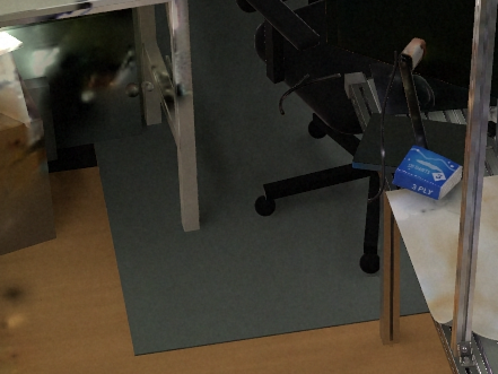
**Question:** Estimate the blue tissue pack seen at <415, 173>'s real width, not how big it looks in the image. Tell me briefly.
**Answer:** The estimated width of the blue tissue pack seen at <415, 173> is 0.4 feet.

